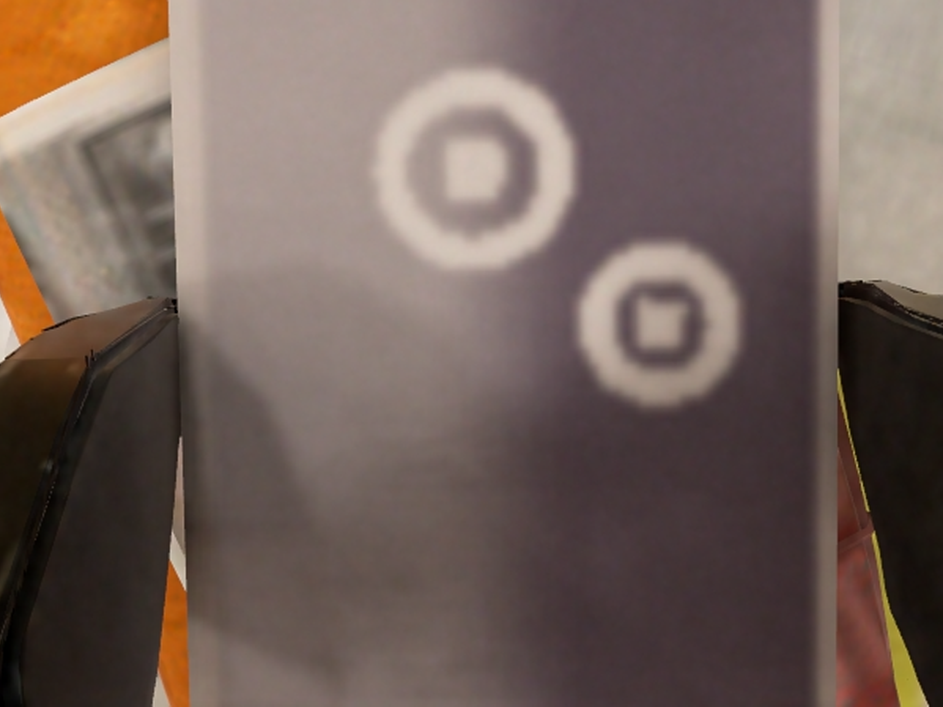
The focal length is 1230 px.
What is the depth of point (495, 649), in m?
0.105
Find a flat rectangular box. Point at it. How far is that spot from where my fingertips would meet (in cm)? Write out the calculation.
Where the fingertips would meet: at (503, 306), depth ≈ 11.0 cm
Flat rectangular box: at (422, 424), depth ≈ 10.3 cm
Ahead = object depth − fingertip depth = 10.3 − 11.0 = -0.7 cm
Right of the fingertips ≈ -0.7 cm
Down from the fingertips ≈ 1.0 cm
Distance = √(ahead² + right² + down²) = √((-0.7)² + (-0.7)² + 1.0²) = 1.4 cm
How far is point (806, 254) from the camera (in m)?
0.103
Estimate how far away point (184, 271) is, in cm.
10.1
